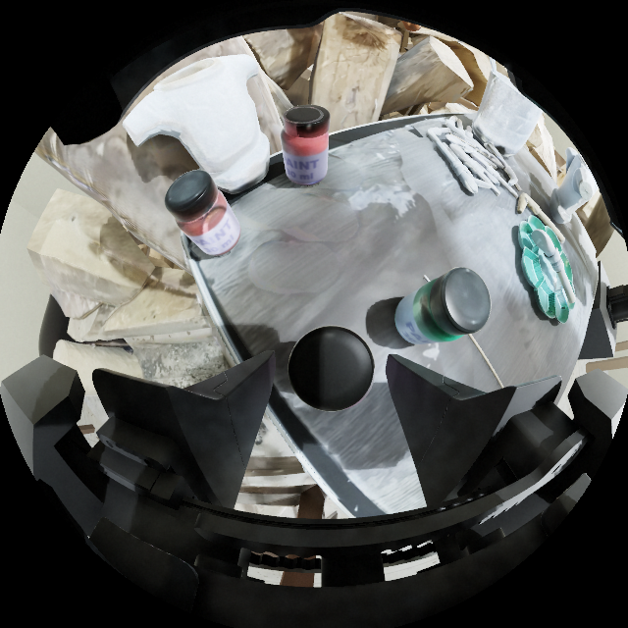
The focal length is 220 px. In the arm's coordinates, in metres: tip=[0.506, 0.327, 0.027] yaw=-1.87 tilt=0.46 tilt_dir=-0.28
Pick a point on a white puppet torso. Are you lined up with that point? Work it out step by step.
White puppet torso: pixel (188, 106)
Going straight down, the gripper lands at: (328, 360)
Gap right in the picture ≈ -0.090 m
Gap up in the picture ≈ 0.140 m
Picture right, in the arm's axes = (cos(yaw), sin(yaw)) = (cos(-1.87), sin(-1.87)) = (-0.295, -0.956)
Picture up, in the arm's axes = (-sin(yaw), cos(yaw)) = (0.956, -0.295)
Move = gap right · picture right + gap up · picture up = -0.090 · (-0.295, -0.956) + 0.140 · (0.956, -0.295) = (0.160, 0.045) m
Target = tip + move = (0.506, 0.327) + (0.160, 0.045) = (0.666, 0.372) m
Length of the move = √(0.160² + 0.045²) = 0.166 m
Lined up (within 0.02 m)? 0.166 ≥ 0.02, so no
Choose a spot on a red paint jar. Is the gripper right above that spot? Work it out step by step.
Red paint jar: pixel (299, 166)
Going straight down, the gripper lands at: (328, 360)
Gap right in the picture ≈ -0.025 m
Gap up in the picture ≈ 0.136 m
Picture right, in the arm's axes = (cos(yaw), sin(yaw)) = (cos(-1.87), sin(-1.87)) = (-0.295, -0.956)
Picture up, in the arm's axes = (-sin(yaw), cos(yaw)) = (0.956, -0.295)
Move = gap right · picture right + gap up · picture up = -0.025 · (-0.295, -0.956) + 0.136 · (0.956, -0.295) = (0.137, -0.016) m
Target = tip + move = (0.506, 0.327) + (0.137, -0.016) = (0.643, 0.311) m
Length of the move = √(0.137² + (-0.016)²) = 0.138 m
Lined up (within 0.02 m)? 0.138 ≥ 0.02, so no
